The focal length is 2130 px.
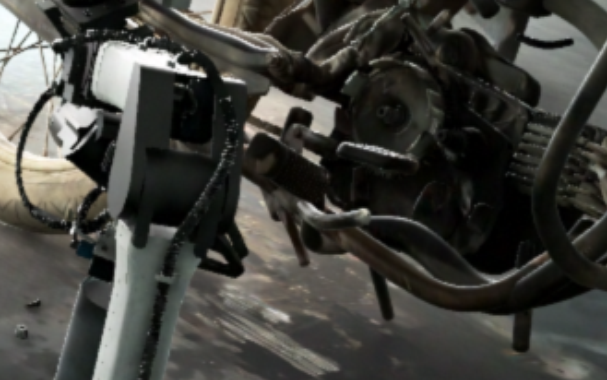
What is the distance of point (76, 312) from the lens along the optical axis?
6.702ft

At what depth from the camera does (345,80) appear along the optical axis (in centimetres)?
223.2

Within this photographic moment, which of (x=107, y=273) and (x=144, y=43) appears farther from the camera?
(x=107, y=273)

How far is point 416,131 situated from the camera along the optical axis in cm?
216.1

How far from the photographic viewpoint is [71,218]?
2436 millimetres

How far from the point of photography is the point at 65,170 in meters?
2.46

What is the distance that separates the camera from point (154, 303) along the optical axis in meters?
1.67

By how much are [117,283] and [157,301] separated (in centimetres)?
4.9

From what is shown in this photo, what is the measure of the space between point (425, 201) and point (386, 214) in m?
0.05

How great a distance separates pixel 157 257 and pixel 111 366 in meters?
0.10

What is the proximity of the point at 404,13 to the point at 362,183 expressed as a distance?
0.594 ft

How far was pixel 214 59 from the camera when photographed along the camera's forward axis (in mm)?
2243

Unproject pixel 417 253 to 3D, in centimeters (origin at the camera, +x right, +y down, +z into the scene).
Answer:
(11.2, 6.3, 211.2)

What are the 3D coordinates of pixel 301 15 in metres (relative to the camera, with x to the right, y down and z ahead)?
(-0.002, -0.188, 2.296)

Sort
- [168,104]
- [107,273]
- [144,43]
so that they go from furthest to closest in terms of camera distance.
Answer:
[107,273], [144,43], [168,104]

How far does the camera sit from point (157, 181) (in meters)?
1.65

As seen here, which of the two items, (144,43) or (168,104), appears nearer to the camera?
(168,104)

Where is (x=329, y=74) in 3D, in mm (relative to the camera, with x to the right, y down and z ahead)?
(27, -121, 2231)

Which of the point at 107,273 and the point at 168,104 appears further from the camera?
the point at 107,273

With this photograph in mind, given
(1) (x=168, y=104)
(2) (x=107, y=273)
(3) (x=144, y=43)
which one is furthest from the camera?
(2) (x=107, y=273)

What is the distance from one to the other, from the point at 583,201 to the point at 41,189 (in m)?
0.69

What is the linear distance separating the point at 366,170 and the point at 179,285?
0.56 meters

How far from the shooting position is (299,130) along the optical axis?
7.064ft
